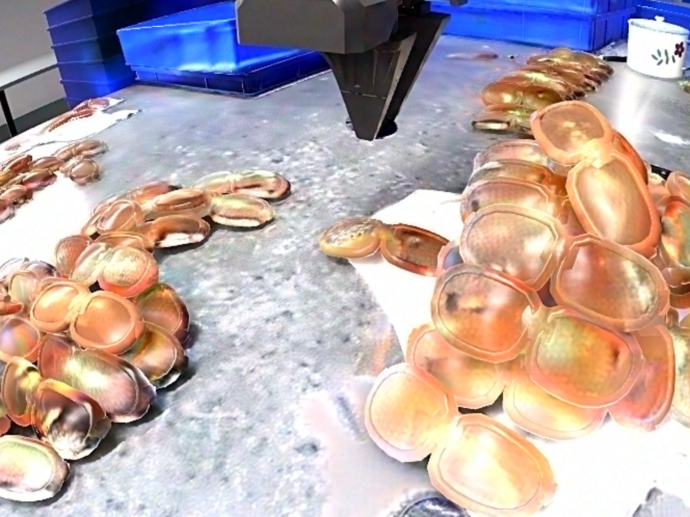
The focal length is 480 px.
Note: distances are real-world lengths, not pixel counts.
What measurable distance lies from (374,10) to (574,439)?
21.2 cm

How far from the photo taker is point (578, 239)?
19.7 centimetres

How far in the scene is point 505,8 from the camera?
0.931 metres

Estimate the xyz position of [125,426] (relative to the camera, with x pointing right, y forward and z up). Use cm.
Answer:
(-12.6, 24.5, -9.6)

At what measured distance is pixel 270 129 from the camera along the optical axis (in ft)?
2.011

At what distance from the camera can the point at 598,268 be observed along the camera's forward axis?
19.1 centimetres

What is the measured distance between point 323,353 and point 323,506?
99 mm

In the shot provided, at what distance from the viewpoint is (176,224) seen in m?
0.394

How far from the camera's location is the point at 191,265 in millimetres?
371

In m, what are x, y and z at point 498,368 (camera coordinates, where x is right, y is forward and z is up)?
(0.072, 0.216, -0.052)

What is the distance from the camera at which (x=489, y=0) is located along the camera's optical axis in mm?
947

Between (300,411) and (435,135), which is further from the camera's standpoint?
(435,135)

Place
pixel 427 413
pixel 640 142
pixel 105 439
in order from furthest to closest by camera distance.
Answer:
pixel 640 142 → pixel 105 439 → pixel 427 413

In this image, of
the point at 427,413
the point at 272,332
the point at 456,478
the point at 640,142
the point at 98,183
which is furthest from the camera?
the point at 98,183

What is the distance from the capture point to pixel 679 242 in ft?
0.635

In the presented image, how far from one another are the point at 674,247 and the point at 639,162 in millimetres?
58

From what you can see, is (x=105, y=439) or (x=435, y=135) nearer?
(x=105, y=439)

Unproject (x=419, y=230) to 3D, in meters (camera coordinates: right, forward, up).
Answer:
(0.053, 0.340, 0.020)

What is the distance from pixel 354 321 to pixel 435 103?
0.442 m

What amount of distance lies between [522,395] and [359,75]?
18.4cm

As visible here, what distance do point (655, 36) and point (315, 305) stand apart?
82.1 centimetres

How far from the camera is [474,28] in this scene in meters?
1.025

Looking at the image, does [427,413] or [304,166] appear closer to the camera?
[427,413]
